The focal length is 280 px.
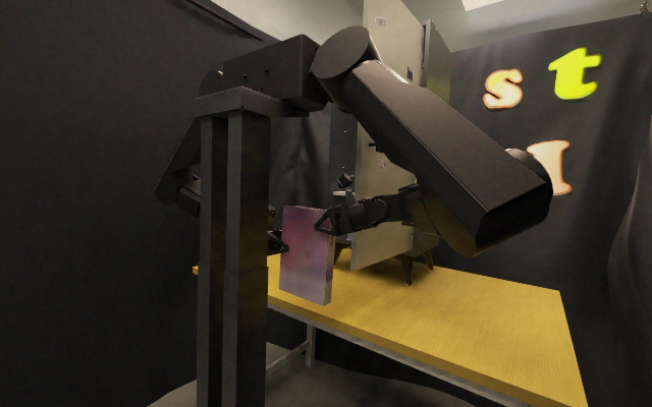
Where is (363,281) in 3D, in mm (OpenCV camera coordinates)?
(143, 299, 1092)

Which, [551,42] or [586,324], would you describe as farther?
[551,42]

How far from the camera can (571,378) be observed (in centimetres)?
56.9

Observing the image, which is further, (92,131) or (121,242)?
(121,242)

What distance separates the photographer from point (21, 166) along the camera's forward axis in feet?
3.232

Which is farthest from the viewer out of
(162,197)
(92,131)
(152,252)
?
(152,252)

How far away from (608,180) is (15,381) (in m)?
2.491

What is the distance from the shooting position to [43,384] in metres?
1.068

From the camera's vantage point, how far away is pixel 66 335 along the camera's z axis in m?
1.116

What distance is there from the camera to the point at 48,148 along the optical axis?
3.401 feet

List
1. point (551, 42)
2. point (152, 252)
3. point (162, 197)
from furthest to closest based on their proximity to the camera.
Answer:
point (551, 42) → point (152, 252) → point (162, 197)

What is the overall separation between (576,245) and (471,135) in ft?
4.617

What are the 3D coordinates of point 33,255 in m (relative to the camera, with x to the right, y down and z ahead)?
(-1.057, 0.189, 1.025)

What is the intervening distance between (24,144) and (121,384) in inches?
42.26

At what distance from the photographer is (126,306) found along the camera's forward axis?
1287mm

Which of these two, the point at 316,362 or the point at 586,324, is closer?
the point at 586,324

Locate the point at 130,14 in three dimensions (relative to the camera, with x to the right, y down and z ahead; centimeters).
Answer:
(-88.6, -85.8, 129.1)

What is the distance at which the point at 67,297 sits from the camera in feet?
3.652

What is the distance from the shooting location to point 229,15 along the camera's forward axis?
1.727 meters

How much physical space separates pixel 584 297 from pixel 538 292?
1.471 feet

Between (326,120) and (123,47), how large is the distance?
3.942 feet

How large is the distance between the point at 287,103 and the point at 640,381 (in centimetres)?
158.2

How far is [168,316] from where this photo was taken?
1444 mm
